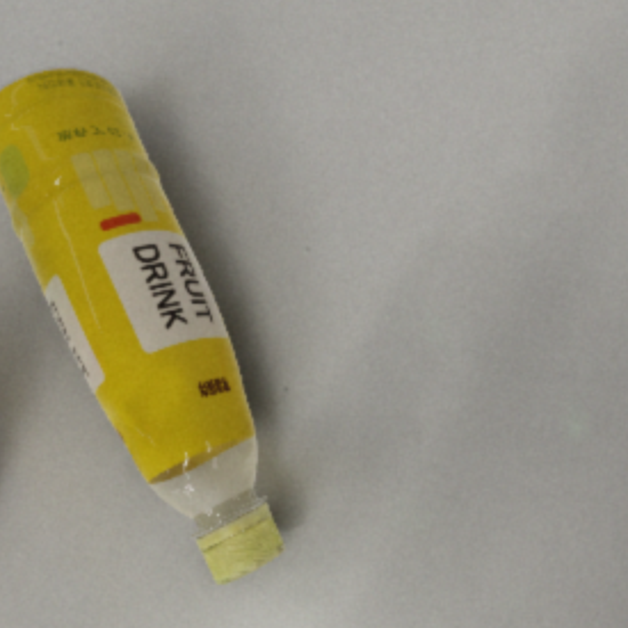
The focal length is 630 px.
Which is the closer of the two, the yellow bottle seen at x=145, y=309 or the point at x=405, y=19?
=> The yellow bottle seen at x=145, y=309, by the look of it.
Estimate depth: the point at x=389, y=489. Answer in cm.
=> That's 27.2 centimetres.
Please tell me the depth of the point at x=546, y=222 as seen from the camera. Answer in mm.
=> 295 millimetres from the camera.
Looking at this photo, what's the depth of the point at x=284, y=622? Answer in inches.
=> 10.3 inches from the camera.
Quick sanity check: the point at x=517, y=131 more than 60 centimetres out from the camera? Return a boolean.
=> False
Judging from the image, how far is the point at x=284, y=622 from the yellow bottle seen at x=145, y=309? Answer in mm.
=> About 141 millimetres, straight-line.
